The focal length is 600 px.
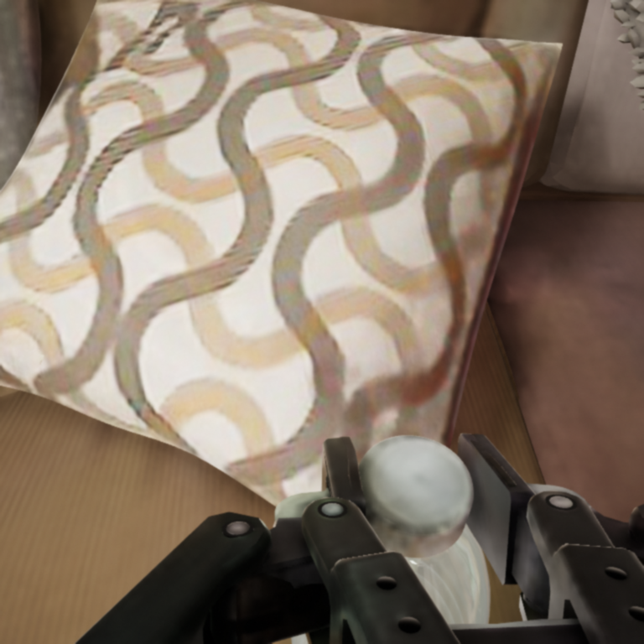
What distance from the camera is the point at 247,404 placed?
0.41 meters

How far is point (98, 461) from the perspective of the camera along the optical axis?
0.44 m

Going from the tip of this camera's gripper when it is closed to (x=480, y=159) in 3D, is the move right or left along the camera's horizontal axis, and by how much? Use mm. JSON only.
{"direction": "right", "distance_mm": 110}

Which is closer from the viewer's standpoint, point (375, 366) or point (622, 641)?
point (622, 641)

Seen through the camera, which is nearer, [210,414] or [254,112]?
[210,414]

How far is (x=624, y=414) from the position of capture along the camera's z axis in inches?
20.92

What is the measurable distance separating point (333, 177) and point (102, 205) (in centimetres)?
18.8

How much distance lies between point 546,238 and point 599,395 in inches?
10.34

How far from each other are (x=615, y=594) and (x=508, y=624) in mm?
16

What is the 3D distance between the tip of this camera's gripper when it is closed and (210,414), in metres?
0.27

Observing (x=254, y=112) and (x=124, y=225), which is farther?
(x=254, y=112)

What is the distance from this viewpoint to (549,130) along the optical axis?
2.564 feet

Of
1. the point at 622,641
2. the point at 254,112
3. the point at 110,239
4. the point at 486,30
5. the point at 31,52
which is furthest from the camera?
the point at 486,30

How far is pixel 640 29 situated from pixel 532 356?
32.5 cm

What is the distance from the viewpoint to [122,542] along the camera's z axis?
1.302 feet

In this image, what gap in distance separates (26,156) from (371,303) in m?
0.34

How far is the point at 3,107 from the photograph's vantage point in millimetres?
599

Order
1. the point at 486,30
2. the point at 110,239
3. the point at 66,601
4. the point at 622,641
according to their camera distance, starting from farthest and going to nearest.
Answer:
the point at 486,30 > the point at 110,239 > the point at 66,601 > the point at 622,641

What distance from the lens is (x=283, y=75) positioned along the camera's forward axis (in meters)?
0.54

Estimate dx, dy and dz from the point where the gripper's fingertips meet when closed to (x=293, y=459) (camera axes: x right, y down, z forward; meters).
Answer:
(-0.041, 0.052, 0.236)

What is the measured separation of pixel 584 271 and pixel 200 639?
0.69m

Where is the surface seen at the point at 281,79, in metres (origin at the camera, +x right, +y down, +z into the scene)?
(-0.037, -0.218, 0.542)

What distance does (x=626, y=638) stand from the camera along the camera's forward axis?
0.08 m

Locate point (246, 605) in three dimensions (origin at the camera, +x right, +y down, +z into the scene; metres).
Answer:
(-0.013, 0.051, 0.108)

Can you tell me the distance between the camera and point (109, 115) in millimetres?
520

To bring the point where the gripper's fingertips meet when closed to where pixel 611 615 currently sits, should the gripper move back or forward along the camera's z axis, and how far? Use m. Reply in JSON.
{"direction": "back", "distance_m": 0.084}

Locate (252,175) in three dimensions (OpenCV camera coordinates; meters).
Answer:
(-0.057, -0.121, 0.496)
